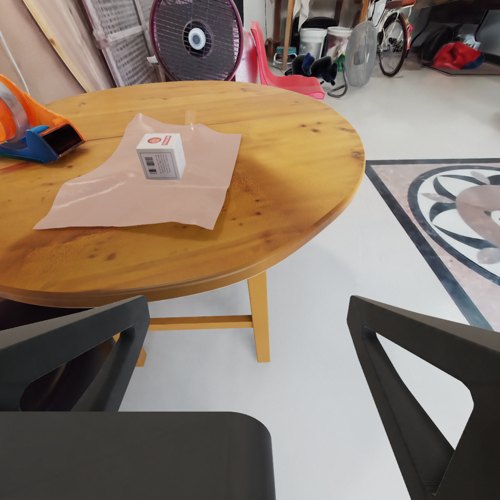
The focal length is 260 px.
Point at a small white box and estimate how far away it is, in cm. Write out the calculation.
Position in the image: (166, 151)
Edge pixels: (160, 133), (160, 180)
Span in pixels = 180 - 133 = 47 px
True span: about 5.8 cm
Distance from the camera = focal length * true span / span in pixels = 260 * 5.8 / 47 = 32.1 cm
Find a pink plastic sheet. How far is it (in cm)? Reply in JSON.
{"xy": [129, 196], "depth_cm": 30.1}
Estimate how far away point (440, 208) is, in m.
1.187
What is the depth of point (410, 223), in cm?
111.7
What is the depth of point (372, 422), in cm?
61.5
